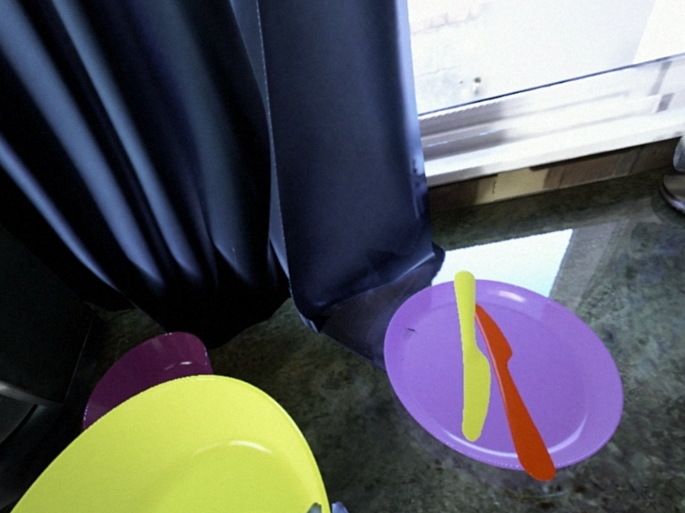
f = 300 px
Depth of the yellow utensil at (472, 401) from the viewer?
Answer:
26.3 cm
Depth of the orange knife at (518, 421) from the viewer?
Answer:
23.0 cm
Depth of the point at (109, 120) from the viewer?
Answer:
31.6 cm
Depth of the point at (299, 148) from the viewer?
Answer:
28.6 cm
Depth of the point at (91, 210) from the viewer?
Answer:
40.5 cm
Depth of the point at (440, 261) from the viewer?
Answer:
41.0 cm
